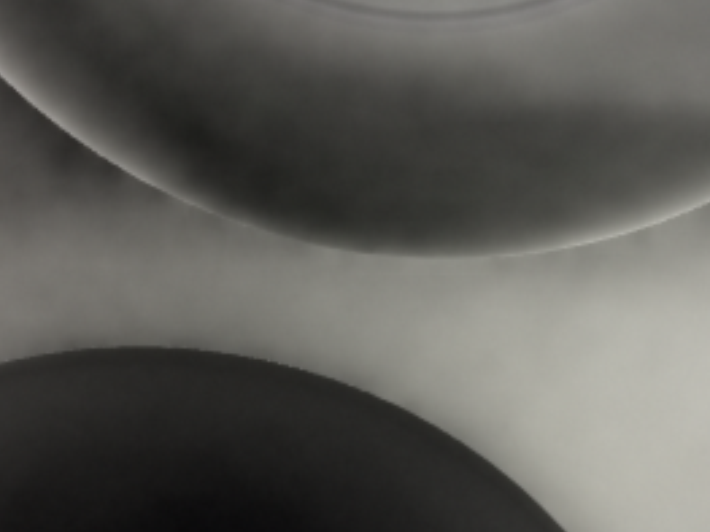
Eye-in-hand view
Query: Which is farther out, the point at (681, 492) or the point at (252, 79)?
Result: the point at (681, 492)
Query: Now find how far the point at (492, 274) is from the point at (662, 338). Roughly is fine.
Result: about 0.03 m
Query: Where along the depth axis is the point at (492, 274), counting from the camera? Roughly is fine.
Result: about 0.27 m
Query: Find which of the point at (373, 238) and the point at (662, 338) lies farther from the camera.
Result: the point at (662, 338)
